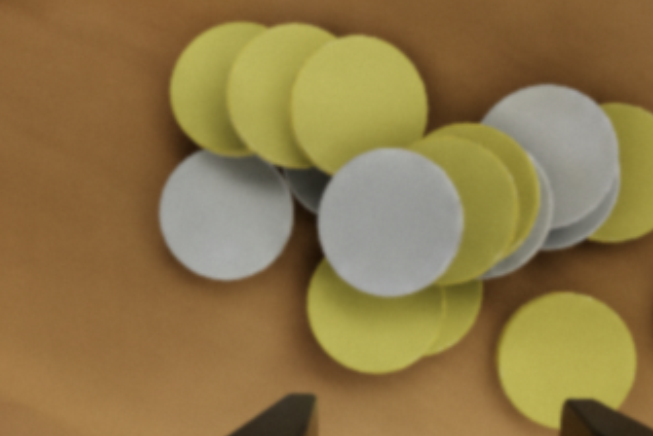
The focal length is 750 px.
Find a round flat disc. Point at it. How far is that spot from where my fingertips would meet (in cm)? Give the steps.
Where the fingertips would meet: at (437, 432), depth ≈ 10.7 cm
Round flat disc: at (220, 196), depth ≈ 15.9 cm
Forward = object depth - fingertip depth = 15.9 - 10.7 = 5.2 cm
Right of the fingertips ≈ -4.0 cm
Down from the fingertips ≈ -3.8 cm
Total distance = √(forward² + right² + down²) = √(5.2² + (-4.0)² + (-3.8)²) = 7.6 cm
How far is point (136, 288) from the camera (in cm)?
16.4
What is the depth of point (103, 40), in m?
0.163
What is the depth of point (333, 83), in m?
0.148
